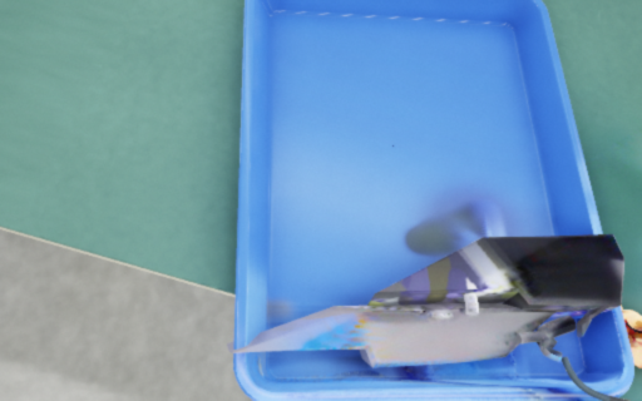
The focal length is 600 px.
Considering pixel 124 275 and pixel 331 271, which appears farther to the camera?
pixel 124 275

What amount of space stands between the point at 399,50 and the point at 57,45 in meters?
0.269

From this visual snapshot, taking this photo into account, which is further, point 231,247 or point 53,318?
point 53,318

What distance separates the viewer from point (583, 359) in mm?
397

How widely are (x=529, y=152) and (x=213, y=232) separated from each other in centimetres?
24.7

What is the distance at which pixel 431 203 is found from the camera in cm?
43.5

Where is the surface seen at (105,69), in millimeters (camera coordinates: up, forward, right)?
(100, 456, -164)

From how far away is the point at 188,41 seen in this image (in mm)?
476

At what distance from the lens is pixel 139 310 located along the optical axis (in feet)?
3.530

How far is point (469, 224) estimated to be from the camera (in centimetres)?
43.1

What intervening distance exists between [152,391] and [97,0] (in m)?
0.731

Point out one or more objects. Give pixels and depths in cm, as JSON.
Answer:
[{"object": "black cable", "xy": [572, 372], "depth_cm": 35.7}]

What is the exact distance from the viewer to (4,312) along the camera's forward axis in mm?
1049

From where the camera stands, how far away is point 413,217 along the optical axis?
428mm

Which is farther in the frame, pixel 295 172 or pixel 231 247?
pixel 295 172

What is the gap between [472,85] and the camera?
1.590ft

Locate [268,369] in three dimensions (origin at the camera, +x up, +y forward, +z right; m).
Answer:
(-0.105, 0.373, -0.032)

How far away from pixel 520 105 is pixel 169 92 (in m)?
0.276
